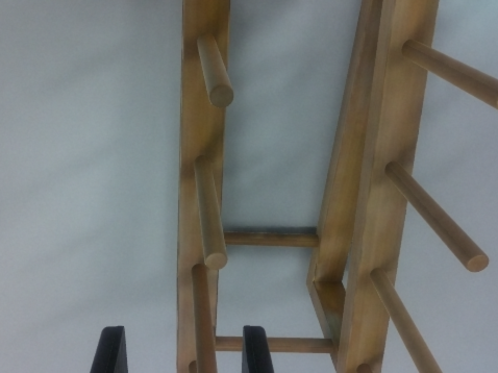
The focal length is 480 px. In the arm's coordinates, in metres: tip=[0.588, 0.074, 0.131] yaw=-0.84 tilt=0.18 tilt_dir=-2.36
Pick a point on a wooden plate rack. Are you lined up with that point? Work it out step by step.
Wooden plate rack: pixel (358, 219)
Spot straight below the gripper: (185, 180)
Gap right in the picture ~ 0.094 m
Gap up in the picture ~ -0.025 m
Picture right, in the arm's axes = (cos(yaw), sin(yaw)) = (cos(-0.84), sin(-0.84)) = (0.667, -0.745)
Picture up, in the arm's axes = (-sin(yaw), cos(yaw)) = (0.745, 0.667)
Move = gap right * picture right + gap up * picture up = 0.094 * (0.667, -0.745) + (-0.025) * (0.745, 0.667) = (0.044, -0.087) m
Goal = tip + move = (0.588, 0.074) + (0.044, -0.087) = (0.632, -0.013) m
Length of the move = sqrt(0.044**2 + (-0.087)**2) = 0.097 m
Lined up (within 0.02 m)? 0.097 >= 0.02, so no
